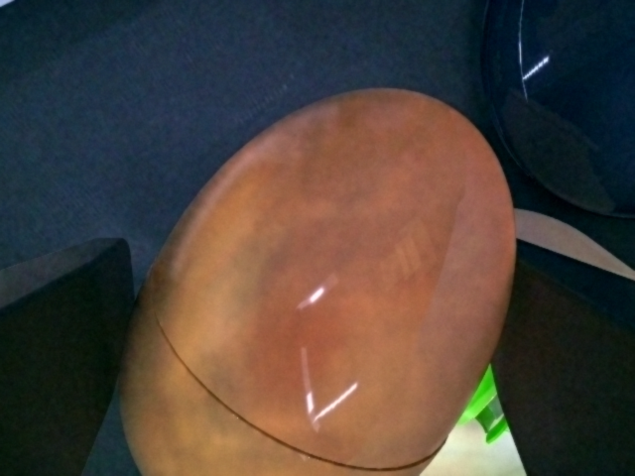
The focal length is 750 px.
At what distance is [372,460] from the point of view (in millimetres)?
78

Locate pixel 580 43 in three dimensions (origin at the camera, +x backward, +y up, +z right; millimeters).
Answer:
(-179, 46, 63)

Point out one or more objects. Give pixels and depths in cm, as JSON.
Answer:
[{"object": "egg", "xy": [394, 227], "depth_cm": 7.1}]

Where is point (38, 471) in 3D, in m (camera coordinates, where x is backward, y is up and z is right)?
(-0.073, -0.023, -0.027)

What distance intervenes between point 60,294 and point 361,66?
12.8 cm

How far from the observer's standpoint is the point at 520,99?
18.8cm

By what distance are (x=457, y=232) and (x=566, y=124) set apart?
0.130 meters

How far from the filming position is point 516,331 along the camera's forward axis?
0.084 metres

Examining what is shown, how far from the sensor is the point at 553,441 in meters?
0.076

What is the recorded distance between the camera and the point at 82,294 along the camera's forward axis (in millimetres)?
81

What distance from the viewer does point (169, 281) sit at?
0.267 feet

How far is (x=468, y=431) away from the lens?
25.5 centimetres

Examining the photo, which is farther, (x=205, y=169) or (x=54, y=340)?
(x=205, y=169)

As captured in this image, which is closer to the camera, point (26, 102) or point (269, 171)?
point (269, 171)

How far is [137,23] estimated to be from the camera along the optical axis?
0.173m

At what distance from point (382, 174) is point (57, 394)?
4.0 cm

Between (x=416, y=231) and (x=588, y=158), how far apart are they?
0.462 ft

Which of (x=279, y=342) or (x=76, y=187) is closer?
(x=279, y=342)
